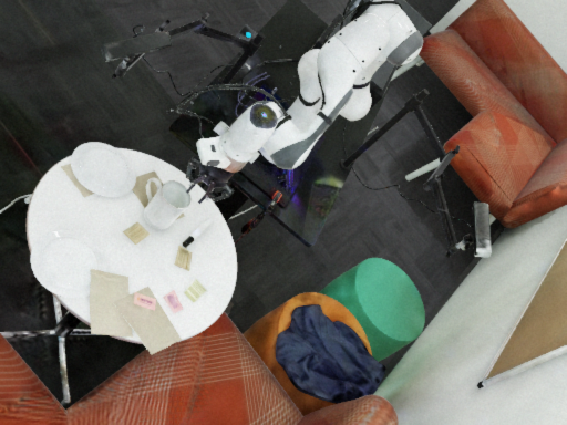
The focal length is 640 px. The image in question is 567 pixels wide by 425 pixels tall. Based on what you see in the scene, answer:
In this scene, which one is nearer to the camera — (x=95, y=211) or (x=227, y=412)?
(x=95, y=211)

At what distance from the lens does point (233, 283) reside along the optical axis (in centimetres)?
185.2

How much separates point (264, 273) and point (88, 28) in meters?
1.465

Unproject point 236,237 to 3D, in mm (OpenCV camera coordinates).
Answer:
(-216, 115, 2943)

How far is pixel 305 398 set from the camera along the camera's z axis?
2174mm

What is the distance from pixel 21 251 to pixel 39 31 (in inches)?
45.26

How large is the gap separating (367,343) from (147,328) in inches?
42.24

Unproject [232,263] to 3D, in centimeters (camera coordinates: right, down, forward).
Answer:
(-15.2, 15.2, 188.9)

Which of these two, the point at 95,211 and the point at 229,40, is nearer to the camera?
the point at 95,211

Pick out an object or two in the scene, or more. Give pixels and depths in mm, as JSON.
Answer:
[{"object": "brown rectangular sheet", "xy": [161, 332], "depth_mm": 1629}, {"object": "pink packet", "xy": [143, 301], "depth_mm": 1643}, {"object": "white mug", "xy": [168, 210], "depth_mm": 1720}, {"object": "large white plate", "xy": [58, 250], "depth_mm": 1574}, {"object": "small brown packet", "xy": [142, 232], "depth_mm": 1759}, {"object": "dark blue cloth", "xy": [321, 343], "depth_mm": 2238}]

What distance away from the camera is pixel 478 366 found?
84.09 inches

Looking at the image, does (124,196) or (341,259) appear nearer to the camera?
(124,196)

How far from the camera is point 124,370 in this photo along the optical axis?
1.849 meters

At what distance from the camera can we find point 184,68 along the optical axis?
3359 millimetres

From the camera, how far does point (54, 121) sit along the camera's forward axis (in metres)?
2.696

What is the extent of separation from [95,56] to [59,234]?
165.9 centimetres

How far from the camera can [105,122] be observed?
285.4 centimetres

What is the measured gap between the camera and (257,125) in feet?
4.783
